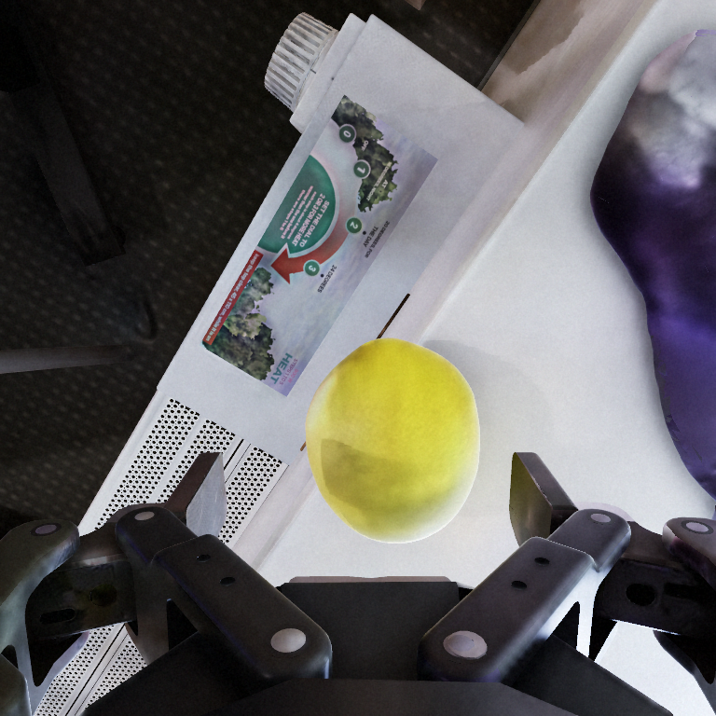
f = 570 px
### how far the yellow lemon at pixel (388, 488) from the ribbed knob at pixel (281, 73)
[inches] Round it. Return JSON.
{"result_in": 12}

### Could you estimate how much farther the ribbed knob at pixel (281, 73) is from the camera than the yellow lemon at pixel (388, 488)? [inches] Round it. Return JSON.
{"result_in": 8}

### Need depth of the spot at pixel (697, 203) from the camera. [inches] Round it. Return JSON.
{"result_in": 8}

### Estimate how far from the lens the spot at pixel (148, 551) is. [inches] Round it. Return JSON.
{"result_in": 4}

